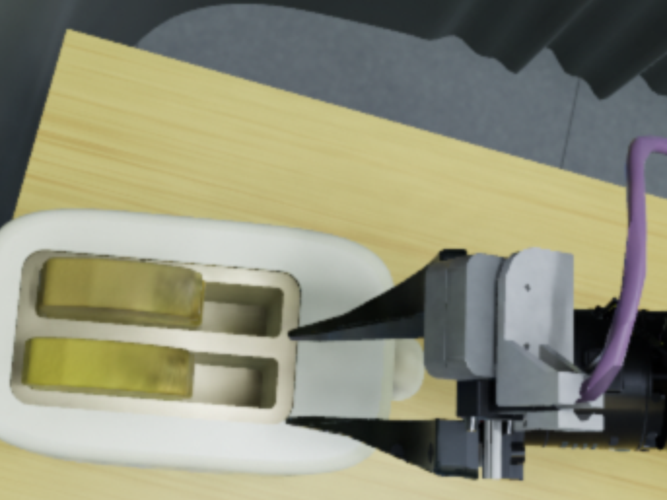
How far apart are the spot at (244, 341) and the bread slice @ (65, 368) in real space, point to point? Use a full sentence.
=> From the spot at (244, 341) to the bread slice @ (65, 368) it is 0.110 metres.
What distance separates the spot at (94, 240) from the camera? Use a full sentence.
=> The spot at (94, 240) sits 0.650 metres from the camera.
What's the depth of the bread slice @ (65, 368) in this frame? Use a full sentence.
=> From the lens, the bread slice @ (65, 368) is about 0.588 metres away.
